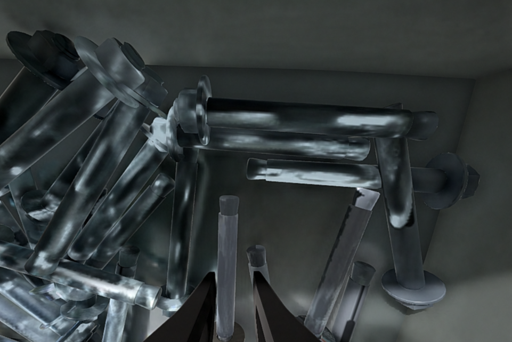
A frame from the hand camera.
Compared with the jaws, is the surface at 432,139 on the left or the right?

Right

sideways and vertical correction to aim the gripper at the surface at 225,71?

0.1 inches to the left and 3.7 inches up

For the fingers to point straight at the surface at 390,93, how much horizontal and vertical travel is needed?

2.6 inches to the right and 3.3 inches up

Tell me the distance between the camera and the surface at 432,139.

3.5 inches

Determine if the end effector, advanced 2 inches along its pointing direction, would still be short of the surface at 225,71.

Nope

